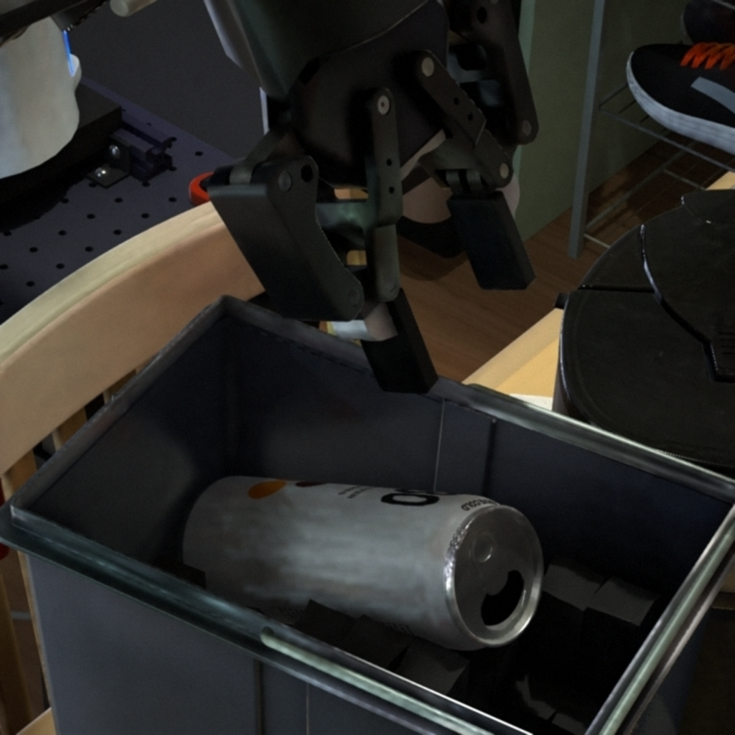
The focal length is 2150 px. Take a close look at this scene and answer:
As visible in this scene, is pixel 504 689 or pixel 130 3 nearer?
pixel 130 3

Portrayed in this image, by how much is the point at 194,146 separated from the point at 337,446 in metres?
0.69

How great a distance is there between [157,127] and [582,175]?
1207 mm

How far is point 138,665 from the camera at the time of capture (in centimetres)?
74.6

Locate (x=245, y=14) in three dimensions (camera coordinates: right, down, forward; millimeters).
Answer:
(-37, -108, 659)

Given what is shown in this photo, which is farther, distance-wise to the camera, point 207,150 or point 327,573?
point 207,150

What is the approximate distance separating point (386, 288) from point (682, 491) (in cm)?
14.0

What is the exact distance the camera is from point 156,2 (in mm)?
1661

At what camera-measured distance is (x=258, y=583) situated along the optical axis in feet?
2.62

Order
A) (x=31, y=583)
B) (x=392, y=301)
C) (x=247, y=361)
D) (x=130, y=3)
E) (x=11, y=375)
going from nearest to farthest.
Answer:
(x=130, y=3)
(x=392, y=301)
(x=31, y=583)
(x=247, y=361)
(x=11, y=375)

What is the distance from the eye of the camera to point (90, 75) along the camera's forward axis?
158.0 centimetres

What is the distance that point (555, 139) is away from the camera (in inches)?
105.98

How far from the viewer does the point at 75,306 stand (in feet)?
4.00

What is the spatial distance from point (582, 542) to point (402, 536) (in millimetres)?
81

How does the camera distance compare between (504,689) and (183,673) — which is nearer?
(183,673)

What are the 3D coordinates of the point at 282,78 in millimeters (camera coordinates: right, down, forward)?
(-26, -89, 667)

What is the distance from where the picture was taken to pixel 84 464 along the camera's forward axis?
761mm

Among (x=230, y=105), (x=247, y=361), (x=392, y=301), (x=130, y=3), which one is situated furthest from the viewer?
(x=230, y=105)

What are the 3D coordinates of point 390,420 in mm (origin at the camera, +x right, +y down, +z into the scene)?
(9, 20, 811)

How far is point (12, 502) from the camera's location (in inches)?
28.60

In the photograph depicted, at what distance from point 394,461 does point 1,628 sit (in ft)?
1.57

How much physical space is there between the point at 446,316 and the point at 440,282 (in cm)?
6.8

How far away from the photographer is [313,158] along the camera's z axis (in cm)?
69.0
